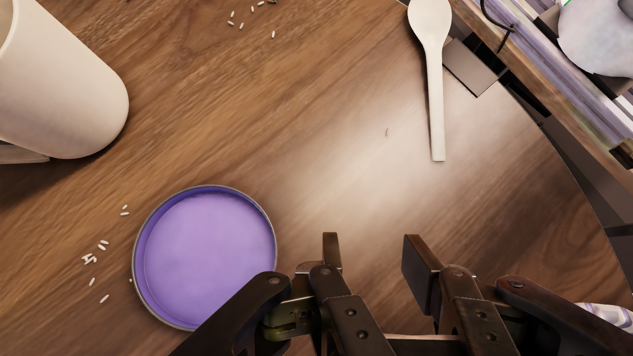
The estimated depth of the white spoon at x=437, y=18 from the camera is 27.7 centimetres.
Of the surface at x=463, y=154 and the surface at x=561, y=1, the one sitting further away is the surface at x=561, y=1.
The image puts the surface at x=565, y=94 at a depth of 53.4 centimetres.
